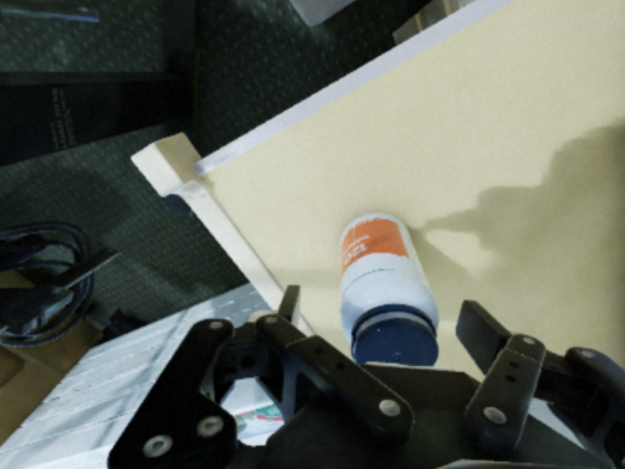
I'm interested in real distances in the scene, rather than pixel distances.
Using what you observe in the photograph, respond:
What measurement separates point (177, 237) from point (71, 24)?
0.556 metres

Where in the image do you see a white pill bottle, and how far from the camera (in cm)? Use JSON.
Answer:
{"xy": [387, 285], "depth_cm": 13.3}

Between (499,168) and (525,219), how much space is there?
0.149ft

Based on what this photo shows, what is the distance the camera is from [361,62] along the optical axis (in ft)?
2.530

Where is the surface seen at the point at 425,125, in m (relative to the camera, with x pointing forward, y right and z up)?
(0.180, 0.069, 0.061)

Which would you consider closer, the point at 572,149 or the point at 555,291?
the point at 572,149

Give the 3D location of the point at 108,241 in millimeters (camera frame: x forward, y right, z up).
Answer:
(1085, -685, -46)

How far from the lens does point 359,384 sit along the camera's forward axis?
0.070m

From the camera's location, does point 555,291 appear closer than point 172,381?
No

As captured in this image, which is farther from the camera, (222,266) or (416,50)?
(222,266)

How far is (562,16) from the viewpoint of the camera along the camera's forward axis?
0.152 metres

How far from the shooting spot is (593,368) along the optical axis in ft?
0.282

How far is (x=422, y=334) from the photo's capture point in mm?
117

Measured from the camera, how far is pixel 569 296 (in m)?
0.220

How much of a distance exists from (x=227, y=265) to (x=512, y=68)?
1.020m

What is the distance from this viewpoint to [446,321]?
0.799ft

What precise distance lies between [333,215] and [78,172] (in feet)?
3.455

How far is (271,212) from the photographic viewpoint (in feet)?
0.707
